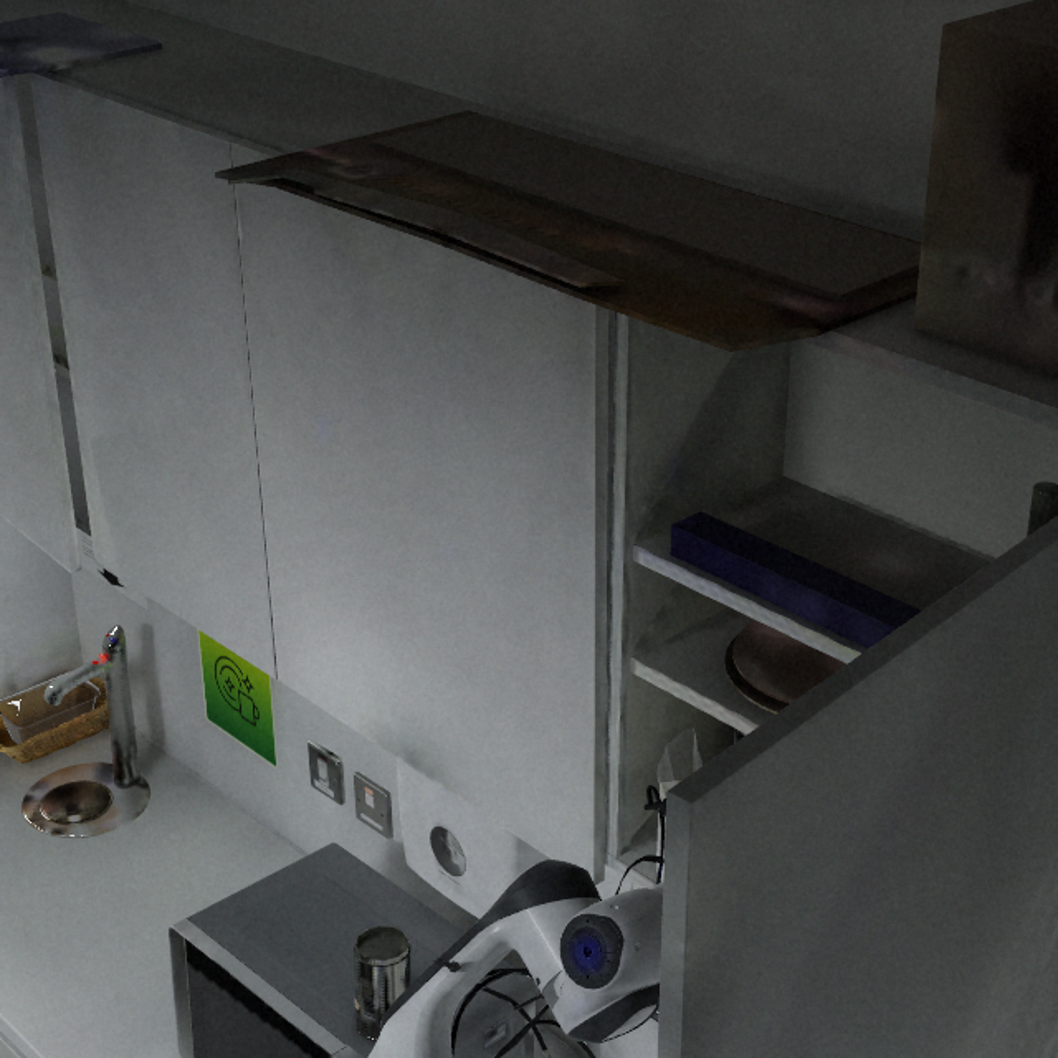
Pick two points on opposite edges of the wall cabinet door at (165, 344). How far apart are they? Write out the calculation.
Actual size ≈ 72.7 cm
Endpoints: (133, 101), (204, 632)
Size in pixels = √((204 − 133)² + (632 − 101)²) = 536 px
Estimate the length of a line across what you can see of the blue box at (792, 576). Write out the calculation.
Actual size ≈ 5.4 cm
Endpoints: (779, 606), (801, 557)
Size in pixels = √((801 − 779)² + (606 − 557)²) = 54 px
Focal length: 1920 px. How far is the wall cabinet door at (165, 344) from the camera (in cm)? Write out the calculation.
Depth = focal length × actual size ÷ size in pixels = 1920 × 72.7 ÷ 536 = 260.4 cm
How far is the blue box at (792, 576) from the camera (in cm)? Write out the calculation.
Depth = focal length × actual size ÷ size in pixels = 1920 × 5.4 ÷ 54 = 192.0 cm
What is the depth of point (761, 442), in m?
2.052
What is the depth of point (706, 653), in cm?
202.6
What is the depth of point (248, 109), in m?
2.281
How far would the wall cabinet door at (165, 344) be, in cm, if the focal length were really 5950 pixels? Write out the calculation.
Depth = focal length × actual size ÷ size in pixels = 5950 × 72.7 ÷ 536 = 807.0 cm
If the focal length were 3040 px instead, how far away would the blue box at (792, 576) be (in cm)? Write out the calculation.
Depth = focal length × actual size ÷ size in pixels = 3040 × 5.4 ÷ 54 = 304.0 cm
